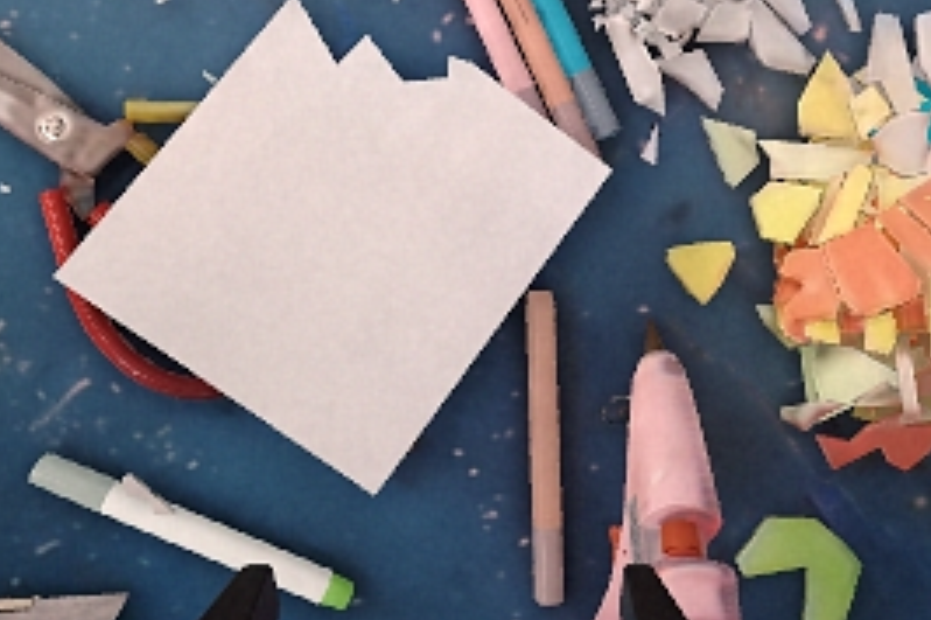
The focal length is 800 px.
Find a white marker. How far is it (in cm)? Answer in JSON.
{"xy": [162, 516], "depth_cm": 29.1}
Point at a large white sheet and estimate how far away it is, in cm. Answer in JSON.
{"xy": [372, 243], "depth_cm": 29.4}
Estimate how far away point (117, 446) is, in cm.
30.2
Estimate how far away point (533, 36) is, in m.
0.331
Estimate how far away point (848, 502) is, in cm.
34.7
